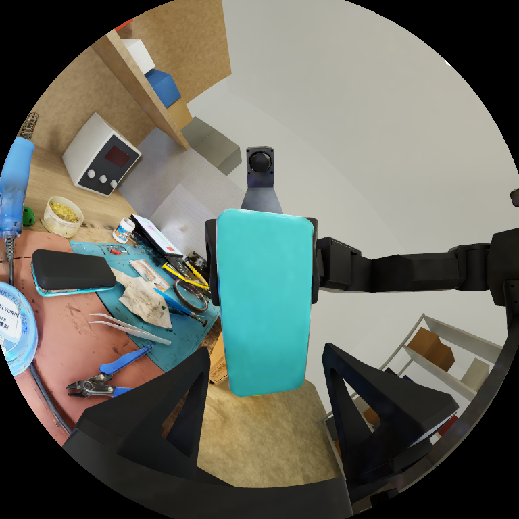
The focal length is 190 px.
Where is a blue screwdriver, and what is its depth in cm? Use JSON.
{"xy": [172, 302], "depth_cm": 26.6}
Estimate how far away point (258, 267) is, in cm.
8.6
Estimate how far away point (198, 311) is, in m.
0.34
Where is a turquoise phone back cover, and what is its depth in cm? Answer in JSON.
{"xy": [256, 294], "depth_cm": 8.7}
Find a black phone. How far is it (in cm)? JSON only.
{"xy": [69, 267], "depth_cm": 12.2}
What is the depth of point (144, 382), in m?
0.13
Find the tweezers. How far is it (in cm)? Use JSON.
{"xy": [146, 335], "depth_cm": 17.6}
